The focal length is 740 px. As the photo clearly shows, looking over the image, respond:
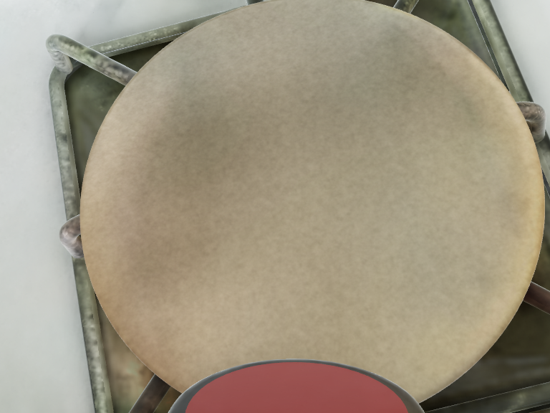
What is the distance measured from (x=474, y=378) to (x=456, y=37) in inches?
6.44

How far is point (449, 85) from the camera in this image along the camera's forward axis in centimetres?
30.1

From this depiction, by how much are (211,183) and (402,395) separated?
7.39 inches

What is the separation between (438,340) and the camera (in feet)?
0.871

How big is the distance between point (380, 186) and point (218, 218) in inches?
2.54

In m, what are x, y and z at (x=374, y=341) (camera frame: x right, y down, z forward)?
(0.036, 0.049, 0.268)

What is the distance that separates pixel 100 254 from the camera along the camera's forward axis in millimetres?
291

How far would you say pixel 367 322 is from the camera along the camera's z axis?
0.270 metres

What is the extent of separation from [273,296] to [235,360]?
0.027 m

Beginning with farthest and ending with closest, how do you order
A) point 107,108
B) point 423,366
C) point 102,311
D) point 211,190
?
1. point 107,108
2. point 102,311
3. point 211,190
4. point 423,366

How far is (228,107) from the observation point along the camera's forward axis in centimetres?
30.8

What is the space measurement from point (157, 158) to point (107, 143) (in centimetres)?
2.3

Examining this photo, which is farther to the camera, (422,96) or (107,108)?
(107,108)

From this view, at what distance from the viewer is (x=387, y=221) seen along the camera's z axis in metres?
0.283

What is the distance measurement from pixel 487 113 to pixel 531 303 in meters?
0.076

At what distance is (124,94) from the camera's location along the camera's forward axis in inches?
12.42

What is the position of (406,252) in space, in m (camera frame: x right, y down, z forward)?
(0.049, 0.017, 0.278)

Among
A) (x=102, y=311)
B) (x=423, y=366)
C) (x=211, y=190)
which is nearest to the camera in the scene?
(x=423, y=366)

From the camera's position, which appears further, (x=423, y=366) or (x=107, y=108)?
(x=107, y=108)

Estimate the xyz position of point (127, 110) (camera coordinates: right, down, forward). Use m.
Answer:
(-0.063, -0.040, 0.313)

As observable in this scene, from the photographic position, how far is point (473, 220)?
0.280 metres

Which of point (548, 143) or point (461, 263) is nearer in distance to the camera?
point (461, 263)

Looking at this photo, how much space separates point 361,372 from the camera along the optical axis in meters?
0.126
